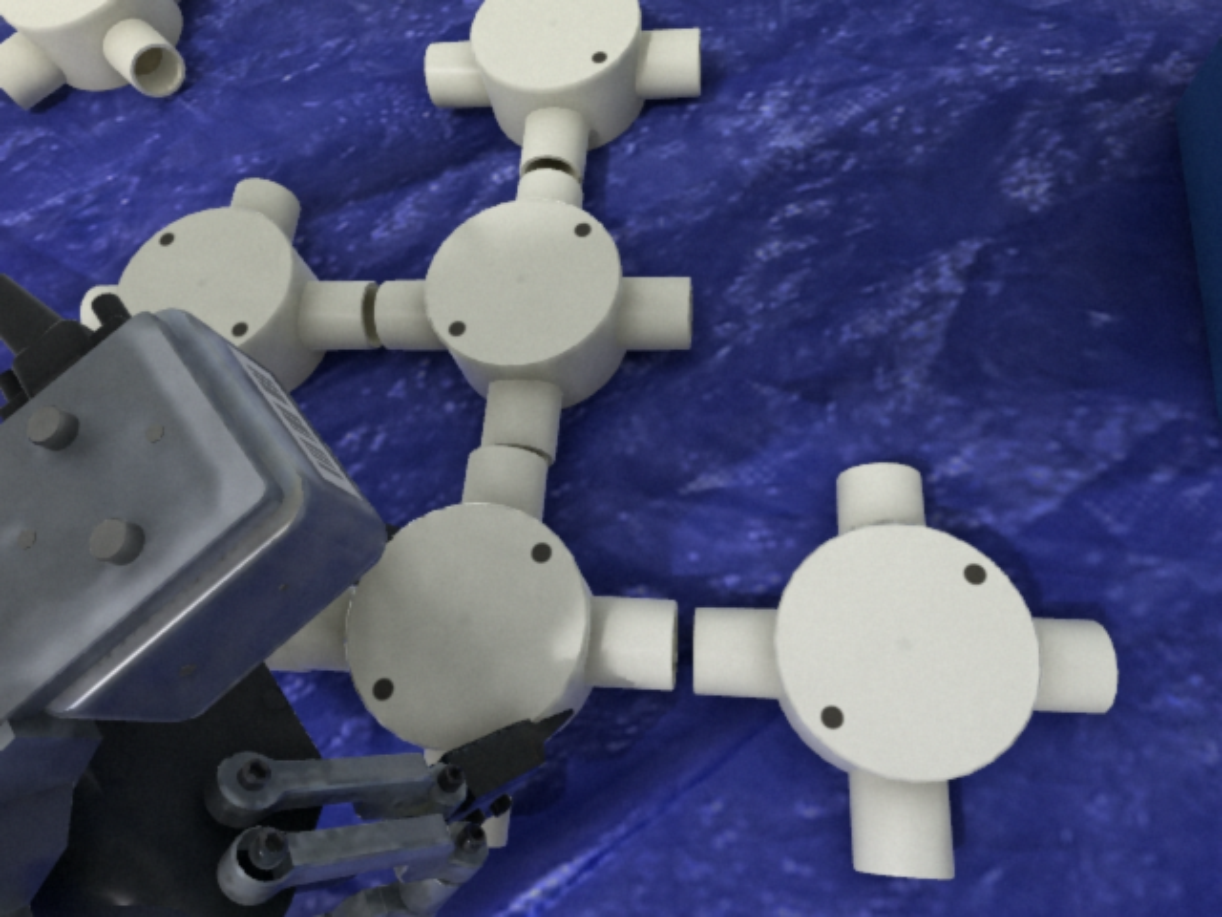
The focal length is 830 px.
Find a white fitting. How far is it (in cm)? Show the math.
Pixel: (527, 281)
Edge pixels: (462, 223), (600, 387)
Size in pixels = sqrt((600 - 462)^2 + (387 - 223)^2) = 214 px
Real size ≈ 7.3 cm
Distance = focal length * real size / size in pixels = 830 * 7.3 / 214 = 28.3 cm
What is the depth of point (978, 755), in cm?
20.2
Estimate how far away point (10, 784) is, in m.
0.100
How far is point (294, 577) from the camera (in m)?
0.109
